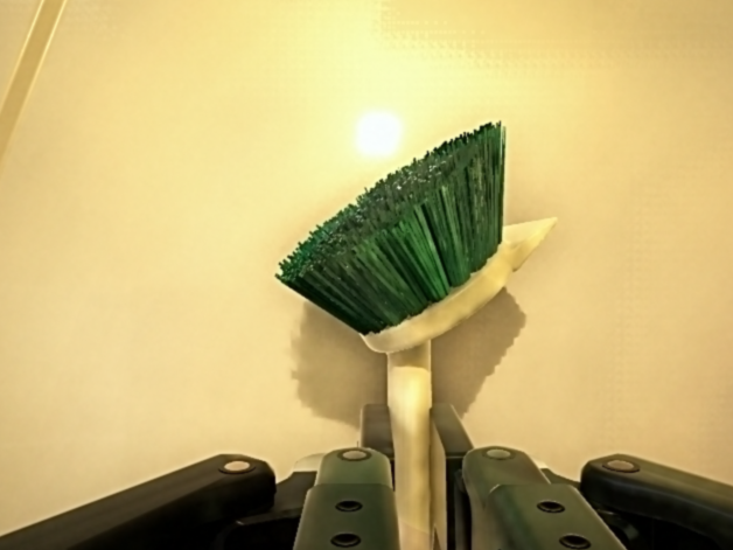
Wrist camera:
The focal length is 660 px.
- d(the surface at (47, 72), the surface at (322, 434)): 13.7 cm
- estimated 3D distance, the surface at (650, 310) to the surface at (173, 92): 15.3 cm
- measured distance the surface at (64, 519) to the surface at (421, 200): 8.4 cm
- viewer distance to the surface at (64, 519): 8.5 cm
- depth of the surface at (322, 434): 17.8 cm
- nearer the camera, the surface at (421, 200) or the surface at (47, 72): The surface at (421, 200)
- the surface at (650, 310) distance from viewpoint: 18.5 cm
